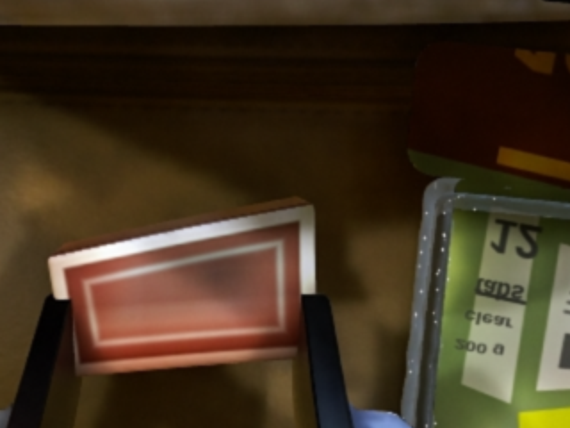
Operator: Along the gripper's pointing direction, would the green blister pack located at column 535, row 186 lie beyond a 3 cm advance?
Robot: yep
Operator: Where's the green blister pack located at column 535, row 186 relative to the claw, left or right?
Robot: right
